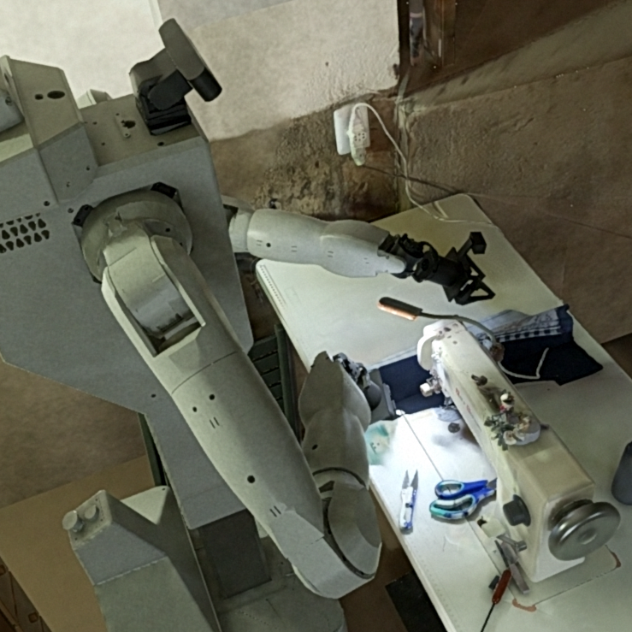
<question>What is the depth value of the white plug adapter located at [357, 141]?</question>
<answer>6.7 ft.</answer>
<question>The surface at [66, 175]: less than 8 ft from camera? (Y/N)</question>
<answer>Y.</answer>
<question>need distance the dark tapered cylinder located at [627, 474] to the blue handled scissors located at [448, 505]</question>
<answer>1.0 ft.</answer>
